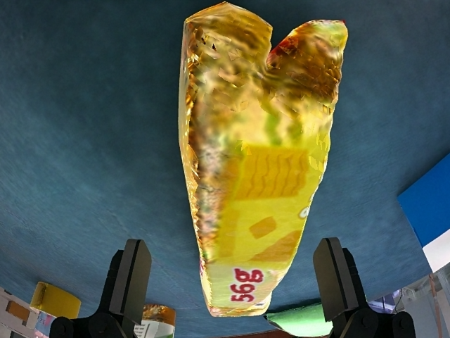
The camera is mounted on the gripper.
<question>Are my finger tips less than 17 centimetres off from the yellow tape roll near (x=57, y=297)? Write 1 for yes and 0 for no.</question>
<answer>0</answer>
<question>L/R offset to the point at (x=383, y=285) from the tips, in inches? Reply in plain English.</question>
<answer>The left/right displacement of the point at (x=383, y=285) relative to the tool tip is 10.2 inches to the right.</answer>
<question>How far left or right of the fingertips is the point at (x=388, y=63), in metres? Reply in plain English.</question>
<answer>Laterally, the point at (x=388, y=63) lies away from the gripper tips by 0.077 metres to the right.</answer>
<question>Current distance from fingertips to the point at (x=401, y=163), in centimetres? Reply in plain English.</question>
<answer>Straight-line range from the fingertips to the point at (x=401, y=163): 12.4 centimetres.</answer>
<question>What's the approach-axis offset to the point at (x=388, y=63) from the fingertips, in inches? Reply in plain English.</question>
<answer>The along-axis distance from the fingertips to the point at (x=388, y=63) works out to 1.5 inches.</answer>
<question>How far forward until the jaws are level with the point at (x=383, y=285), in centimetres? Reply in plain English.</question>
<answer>Along the tool axis, the point at (x=383, y=285) sits beyond the tool tip by 3.6 centimetres.</answer>
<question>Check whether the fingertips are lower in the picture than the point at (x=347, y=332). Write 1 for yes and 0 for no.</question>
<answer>0.</answer>
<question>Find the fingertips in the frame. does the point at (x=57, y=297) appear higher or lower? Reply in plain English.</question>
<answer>In the frame, the point at (x=57, y=297) appears lower than the fingertips.</answer>
